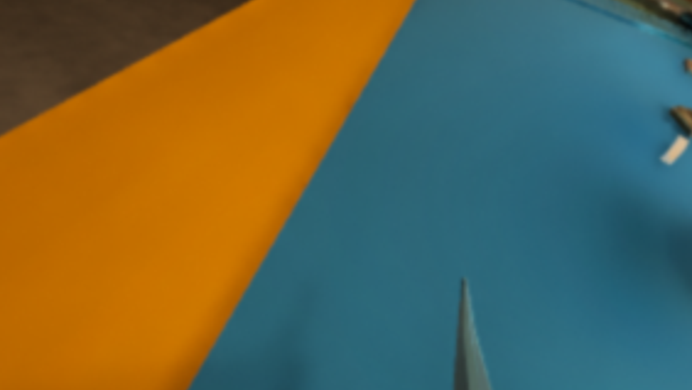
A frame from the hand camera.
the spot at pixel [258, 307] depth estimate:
12.9cm
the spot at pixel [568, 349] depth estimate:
13.5cm
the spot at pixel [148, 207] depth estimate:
14.5cm
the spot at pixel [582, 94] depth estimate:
23.2cm
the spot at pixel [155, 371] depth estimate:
11.7cm
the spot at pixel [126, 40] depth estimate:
150.9cm
